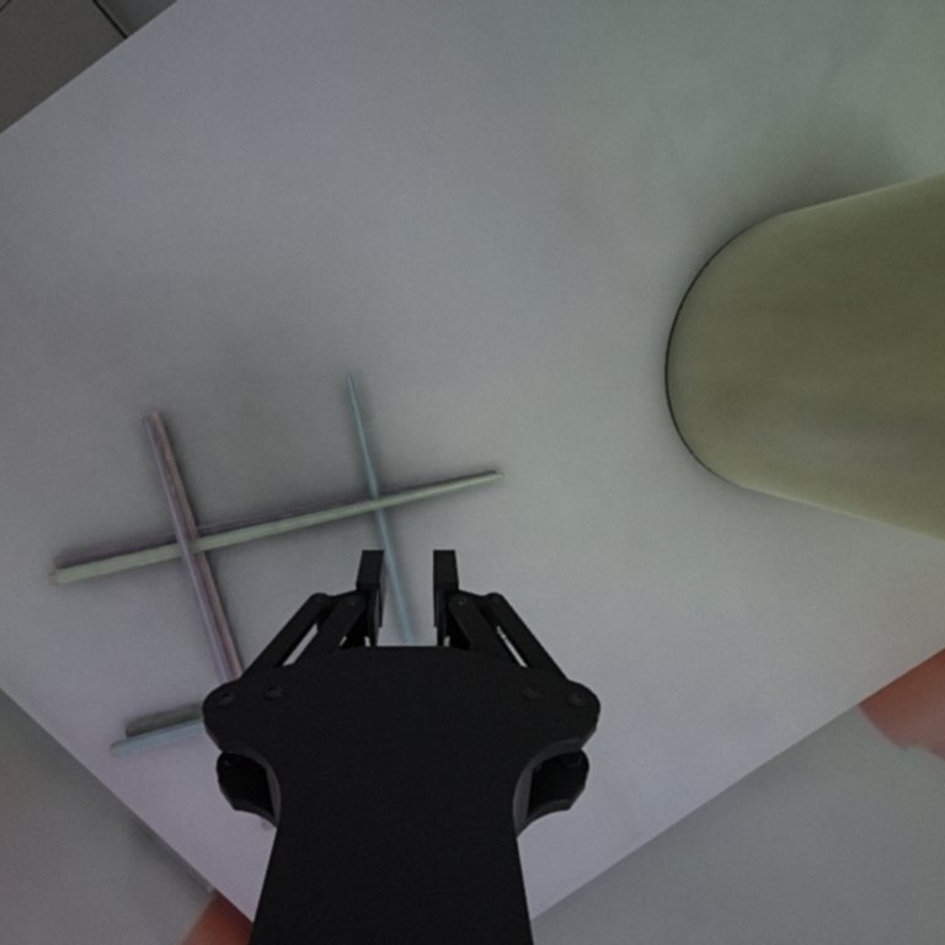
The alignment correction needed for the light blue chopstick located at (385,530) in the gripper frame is 1.6cm to the left and 3.7cm down.
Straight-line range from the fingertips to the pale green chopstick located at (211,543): 13.3cm.
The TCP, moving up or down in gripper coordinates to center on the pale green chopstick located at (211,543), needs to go 3.3cm down.
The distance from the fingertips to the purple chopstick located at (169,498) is 14.2cm.
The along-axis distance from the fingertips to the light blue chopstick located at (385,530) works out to 9.1cm.
